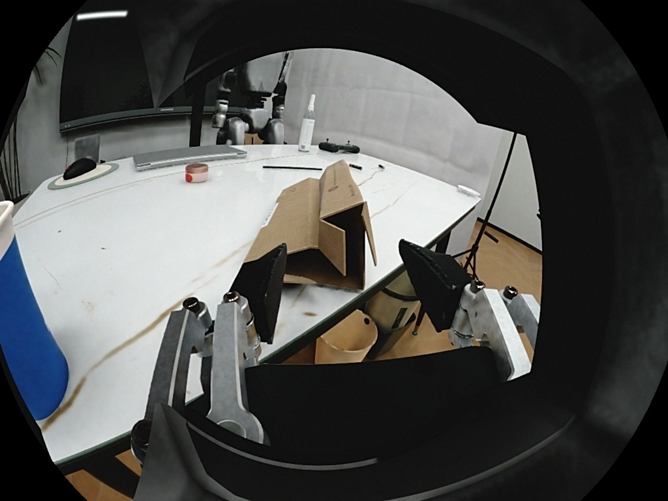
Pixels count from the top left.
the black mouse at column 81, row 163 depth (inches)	13.1
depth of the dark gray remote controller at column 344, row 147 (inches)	38.7
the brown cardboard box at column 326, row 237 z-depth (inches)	6.3
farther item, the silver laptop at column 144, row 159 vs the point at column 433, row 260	silver laptop at column 144, row 159
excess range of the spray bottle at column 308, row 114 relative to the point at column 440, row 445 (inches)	29.6
